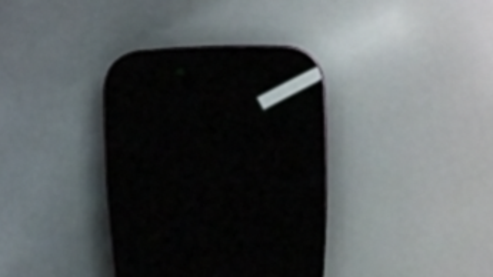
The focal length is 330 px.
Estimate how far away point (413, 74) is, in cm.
10.2
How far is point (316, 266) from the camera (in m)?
0.103
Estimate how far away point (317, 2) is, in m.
0.099
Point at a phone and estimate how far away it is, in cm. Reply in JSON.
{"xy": [177, 232], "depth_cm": 10.2}
